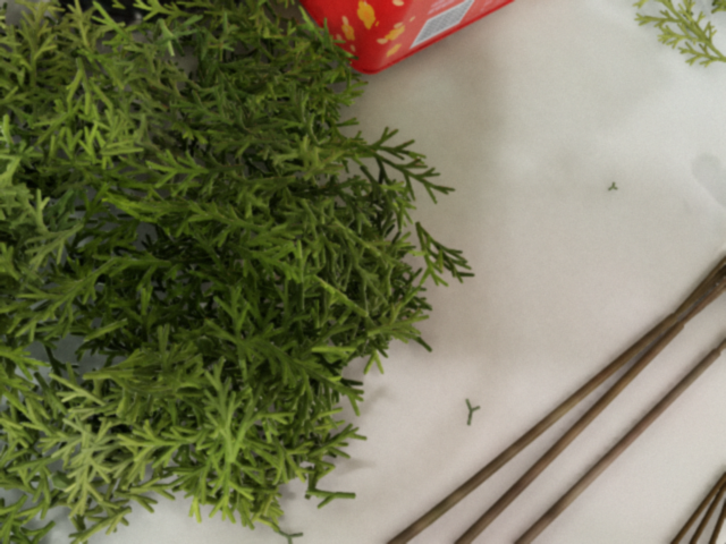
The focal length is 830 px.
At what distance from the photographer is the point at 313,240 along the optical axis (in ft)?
1.083

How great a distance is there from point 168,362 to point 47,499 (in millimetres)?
70

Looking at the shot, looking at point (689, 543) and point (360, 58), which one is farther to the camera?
point (360, 58)

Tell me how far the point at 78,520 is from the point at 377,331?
0.134 meters

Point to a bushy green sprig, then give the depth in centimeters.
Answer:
[42,51], 36.7 centimeters

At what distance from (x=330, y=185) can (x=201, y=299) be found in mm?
72

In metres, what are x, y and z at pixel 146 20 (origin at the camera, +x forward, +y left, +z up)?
(0.401, 0.104, 0.121)

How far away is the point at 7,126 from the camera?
0.335 m

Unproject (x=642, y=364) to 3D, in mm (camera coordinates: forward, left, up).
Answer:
(432, -145, -48)

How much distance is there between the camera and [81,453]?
0.307 m

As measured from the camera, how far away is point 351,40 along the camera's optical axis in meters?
0.436

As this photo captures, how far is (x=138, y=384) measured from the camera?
0.299 m

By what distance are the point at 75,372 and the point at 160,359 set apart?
5.3 cm

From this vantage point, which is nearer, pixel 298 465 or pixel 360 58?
pixel 298 465

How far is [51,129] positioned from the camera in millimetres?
344

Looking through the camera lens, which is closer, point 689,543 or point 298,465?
point 298,465

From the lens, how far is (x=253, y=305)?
1.021 ft

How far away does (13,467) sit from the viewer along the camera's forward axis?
299mm
